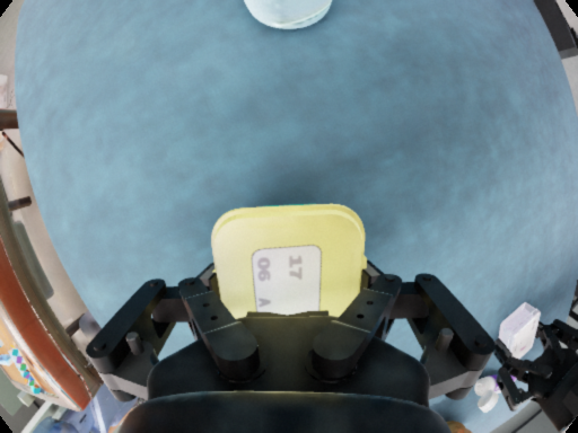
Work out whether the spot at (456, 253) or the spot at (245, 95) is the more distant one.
The spot at (456, 253)

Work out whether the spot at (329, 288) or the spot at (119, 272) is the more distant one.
The spot at (119, 272)

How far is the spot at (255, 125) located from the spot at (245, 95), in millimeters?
Roughly 24 mm

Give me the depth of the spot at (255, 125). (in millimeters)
Roughly 161 mm

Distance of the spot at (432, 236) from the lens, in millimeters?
Roughly 178 mm

